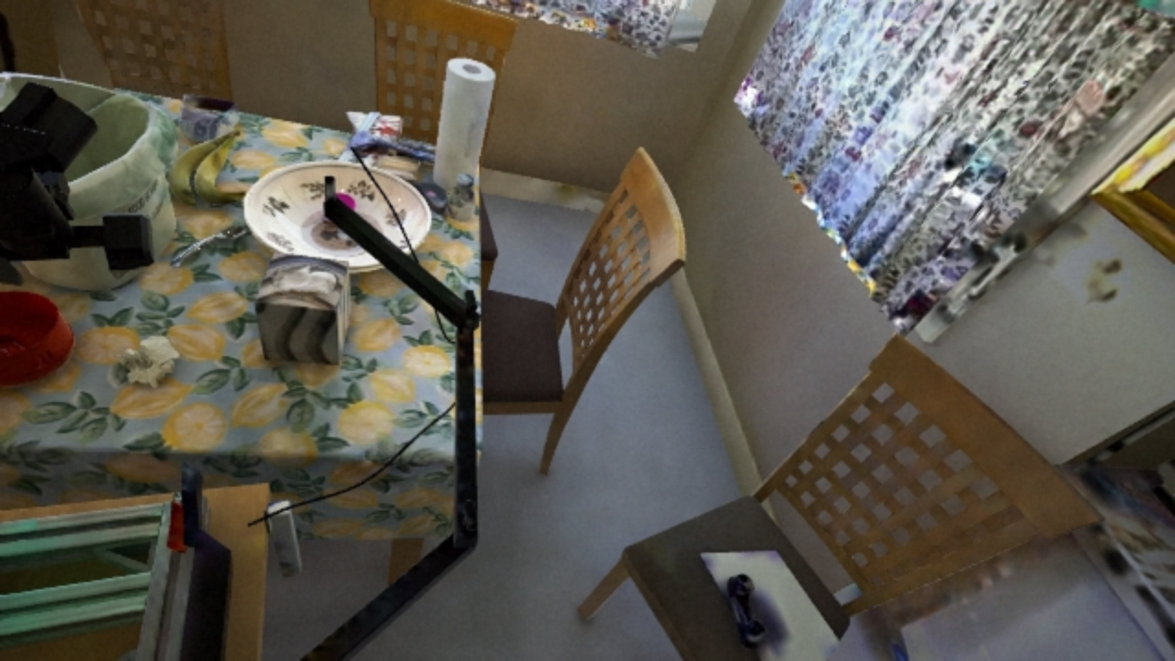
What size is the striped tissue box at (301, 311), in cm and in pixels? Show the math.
Actual size ≈ 16.7 cm
Edge pixels: (295, 361), (308, 257)
Size in the image = √((308 - 295)² + (361 - 257)²) = 105 px
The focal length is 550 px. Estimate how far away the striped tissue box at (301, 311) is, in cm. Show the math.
Distance from the camera = focal length × actual size / size in the image = 550 × 16.7 / 105 = 87.5 cm
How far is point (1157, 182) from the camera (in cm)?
89.3
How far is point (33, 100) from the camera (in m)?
0.519
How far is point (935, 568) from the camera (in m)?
1.067
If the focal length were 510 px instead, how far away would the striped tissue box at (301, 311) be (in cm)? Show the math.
Distance from the camera = focal length × actual size / size in the image = 510 × 16.7 / 105 = 81.1 cm
